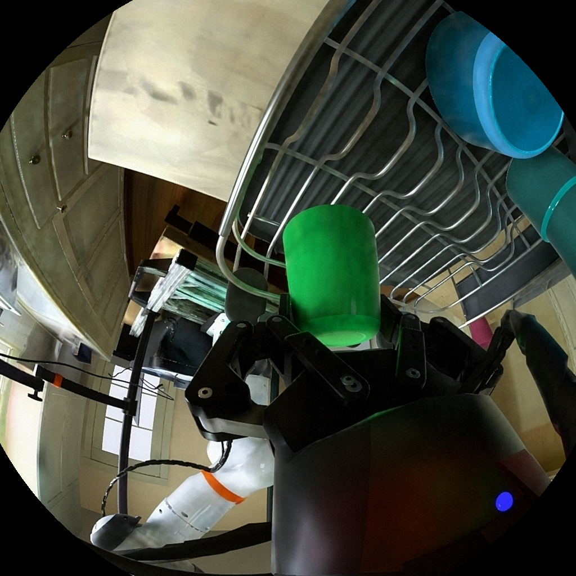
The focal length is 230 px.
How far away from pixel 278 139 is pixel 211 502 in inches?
21.50

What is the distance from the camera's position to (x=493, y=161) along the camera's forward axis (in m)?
0.134

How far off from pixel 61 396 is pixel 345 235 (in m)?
1.951

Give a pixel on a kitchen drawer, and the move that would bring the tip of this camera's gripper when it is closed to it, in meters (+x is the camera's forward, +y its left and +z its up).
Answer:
(46,203), offset (0.192, 0.762, 0.265)

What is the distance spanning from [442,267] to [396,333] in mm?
191

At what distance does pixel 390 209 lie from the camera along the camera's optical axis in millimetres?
217

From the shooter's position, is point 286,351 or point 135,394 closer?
point 286,351

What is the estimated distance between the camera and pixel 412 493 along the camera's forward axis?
0.021m

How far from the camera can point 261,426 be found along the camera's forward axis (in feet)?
0.217

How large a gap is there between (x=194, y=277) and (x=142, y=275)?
0.418ft

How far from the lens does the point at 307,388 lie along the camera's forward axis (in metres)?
0.076

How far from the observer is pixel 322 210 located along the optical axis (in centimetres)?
14.7

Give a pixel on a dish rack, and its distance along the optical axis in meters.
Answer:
(242, 296), 0.199 meters

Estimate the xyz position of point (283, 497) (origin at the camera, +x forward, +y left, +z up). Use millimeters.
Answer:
(36, 1, -48)

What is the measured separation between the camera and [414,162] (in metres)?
0.164

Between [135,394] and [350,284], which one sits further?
[135,394]

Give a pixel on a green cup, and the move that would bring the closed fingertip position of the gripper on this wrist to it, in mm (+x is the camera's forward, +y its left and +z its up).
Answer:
(340, 303), offset (-47, 4, 2)

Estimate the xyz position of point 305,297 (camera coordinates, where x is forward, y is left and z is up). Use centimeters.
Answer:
(13.5, -1.0, -0.6)

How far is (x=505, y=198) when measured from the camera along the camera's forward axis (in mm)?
165

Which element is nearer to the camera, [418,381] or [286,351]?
[418,381]
